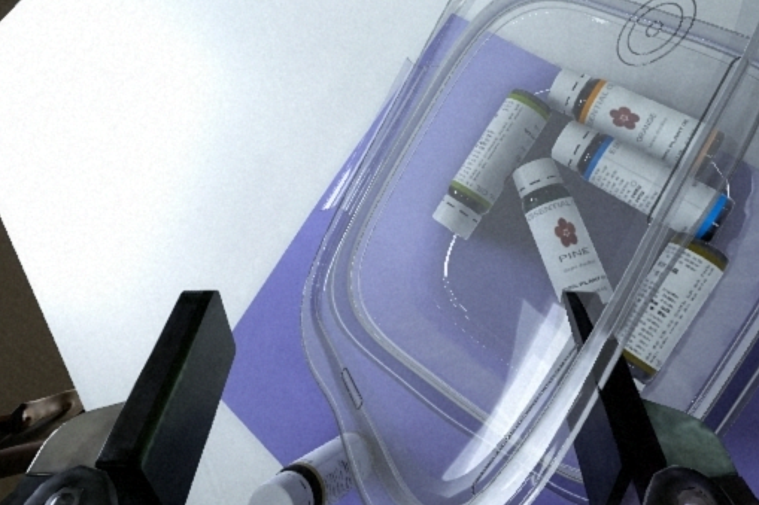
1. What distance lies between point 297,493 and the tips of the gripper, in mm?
Distance is 122 mm.
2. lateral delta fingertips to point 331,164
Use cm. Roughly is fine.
That's 4 cm to the left.
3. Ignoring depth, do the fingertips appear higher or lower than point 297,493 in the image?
In the image, the fingertips appear higher than point 297,493.
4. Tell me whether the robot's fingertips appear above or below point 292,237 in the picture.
In the picture, the robot's fingertips are below point 292,237.
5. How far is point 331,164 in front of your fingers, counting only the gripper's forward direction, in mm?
173 mm along the approach axis.
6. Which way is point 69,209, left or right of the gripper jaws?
It's left for point 69,209.
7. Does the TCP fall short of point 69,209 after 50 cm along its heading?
no
